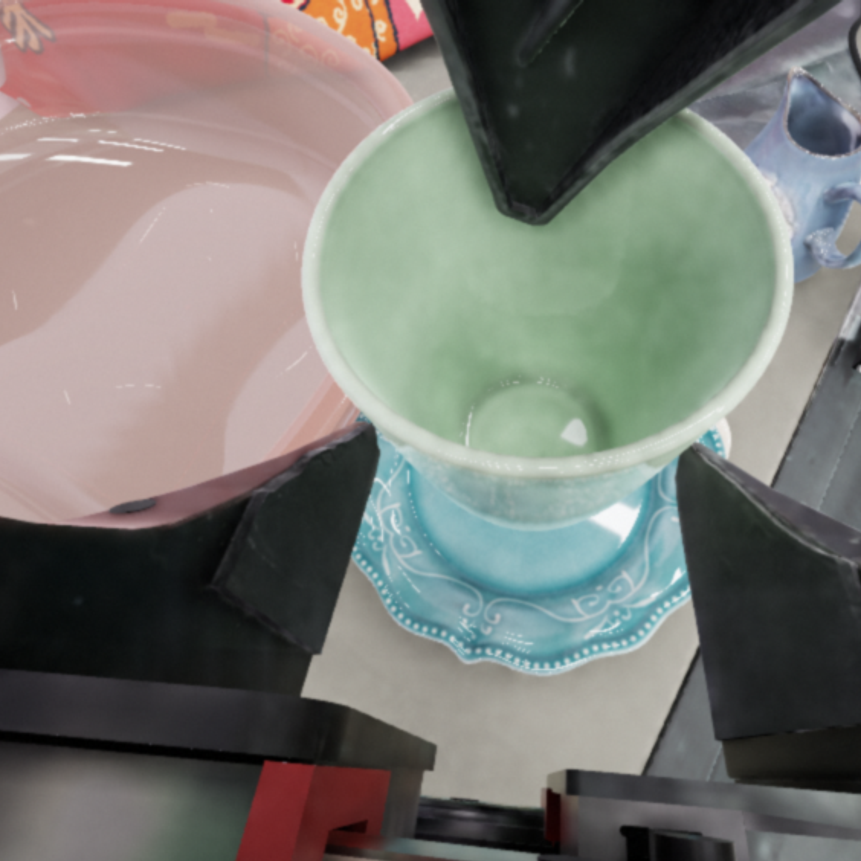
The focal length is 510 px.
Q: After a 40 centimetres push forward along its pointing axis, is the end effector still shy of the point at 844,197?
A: no
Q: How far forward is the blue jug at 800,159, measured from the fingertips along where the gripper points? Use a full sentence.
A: Looking down the gripper's axis, the fingertips are behind the blue jug at 800,159 by 23.4 centimetres.
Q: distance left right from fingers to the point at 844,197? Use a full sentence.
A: The arm's lateral step to align the jaws with the point at 844,197 is 17.7 centimetres to the right.
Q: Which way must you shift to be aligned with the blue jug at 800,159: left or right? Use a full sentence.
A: To bring the tool in line with the blue jug at 800,159, nudge it right.
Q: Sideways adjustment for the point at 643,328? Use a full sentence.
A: The left/right gap between the gripper fingers and the point at 643,328 measures 2.9 centimetres to the right.
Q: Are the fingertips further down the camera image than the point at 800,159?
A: Yes.
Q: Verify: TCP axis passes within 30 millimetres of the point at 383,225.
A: no
